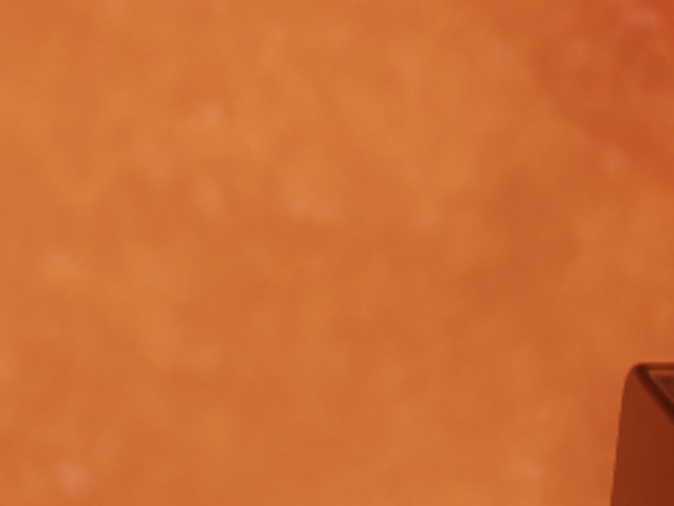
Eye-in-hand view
**Which is farther away in this picture, the surface at (633, 490) or the surface at (482, 360)? Use a full sentence.**
Of the surface at (633, 490) and the surface at (482, 360), the one sitting further away is the surface at (482, 360).

**Depth reading at the surface at (385, 45)? Use a full sentence.**
The picture puts the surface at (385, 45) at a depth of 4.3 inches.

**What's the straight distance from the surface at (233, 280) over to the surface at (482, 360)? Use a full sentence.**
distance from the surface at (233, 280) to the surface at (482, 360) is roughly 0.6 inches

**Say the depth of the surface at (233, 280). Use a full sentence.**
The surface at (233, 280) has a depth from the camera of 4.2 inches.

**How much distance separates the camera from the surface at (70, 300)? Use a full sentence.**
The surface at (70, 300) appears at a camera distance of 4.1 inches.

**Please estimate how far the surface at (75, 164) lies from the surface at (70, 300). Use a full sentence.**
The real-world distance between the surface at (75, 164) and the surface at (70, 300) is approximately 0.3 inches.

**depth of the surface at (457, 341)
Use a full sentence.**
The surface at (457, 341) has a depth from the camera of 4.4 inches.

